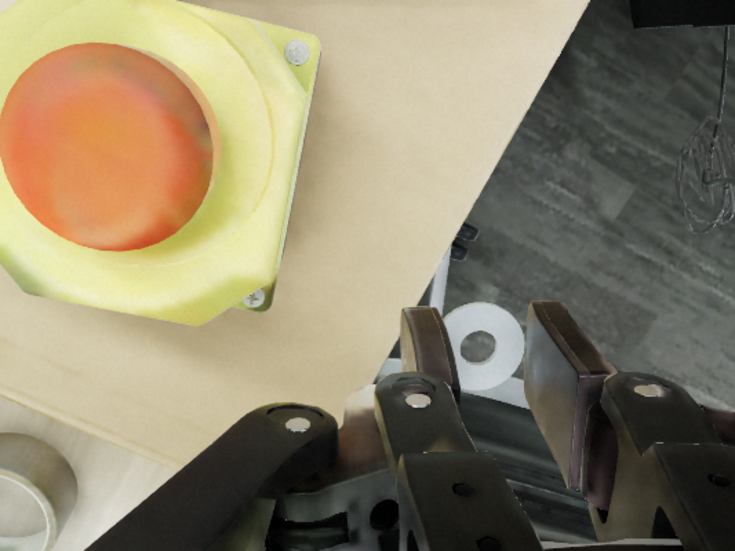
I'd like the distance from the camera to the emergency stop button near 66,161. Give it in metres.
0.166
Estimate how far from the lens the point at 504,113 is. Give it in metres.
0.265
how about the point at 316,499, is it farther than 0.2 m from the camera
no
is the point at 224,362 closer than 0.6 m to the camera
yes
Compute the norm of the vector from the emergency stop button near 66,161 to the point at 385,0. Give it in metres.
0.125
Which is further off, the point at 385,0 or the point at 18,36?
point at 385,0
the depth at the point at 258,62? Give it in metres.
0.191
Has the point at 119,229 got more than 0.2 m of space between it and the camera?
no
